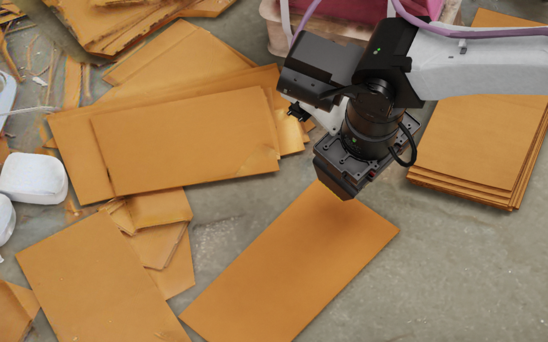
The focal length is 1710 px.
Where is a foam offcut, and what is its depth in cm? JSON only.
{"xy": [36, 171], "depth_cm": 198.5}
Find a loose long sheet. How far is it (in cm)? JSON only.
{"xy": [75, 288], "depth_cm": 190.8}
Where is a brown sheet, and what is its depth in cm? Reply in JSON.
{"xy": [268, 289], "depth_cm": 187.8}
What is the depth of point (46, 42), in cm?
212.5
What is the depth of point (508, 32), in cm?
153.2
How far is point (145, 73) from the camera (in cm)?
207.4
